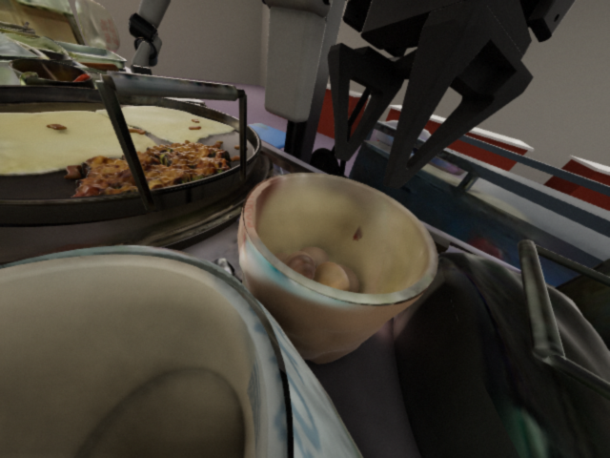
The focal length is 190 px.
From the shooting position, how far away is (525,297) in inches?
5.54

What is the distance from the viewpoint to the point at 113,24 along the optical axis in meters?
1.21

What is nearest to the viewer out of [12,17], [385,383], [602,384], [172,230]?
[602,384]

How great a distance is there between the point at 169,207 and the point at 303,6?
637 mm

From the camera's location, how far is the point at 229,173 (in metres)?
0.34

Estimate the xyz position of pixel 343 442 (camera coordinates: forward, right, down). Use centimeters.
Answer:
(8.1, 1.6, 9.0)

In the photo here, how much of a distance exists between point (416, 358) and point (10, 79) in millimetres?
1131

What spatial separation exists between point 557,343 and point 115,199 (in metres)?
0.41

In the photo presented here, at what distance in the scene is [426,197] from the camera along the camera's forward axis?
2.685ft

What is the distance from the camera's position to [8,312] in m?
0.09

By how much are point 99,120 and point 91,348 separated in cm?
58.0

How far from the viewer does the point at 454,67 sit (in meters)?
0.08

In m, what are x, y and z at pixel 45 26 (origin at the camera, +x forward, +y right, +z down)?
(1.057, -1.420, -1.107)

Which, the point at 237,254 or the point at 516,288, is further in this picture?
the point at 237,254

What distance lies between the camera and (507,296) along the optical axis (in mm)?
167

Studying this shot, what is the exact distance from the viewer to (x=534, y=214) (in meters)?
0.67

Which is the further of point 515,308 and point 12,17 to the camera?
point 12,17
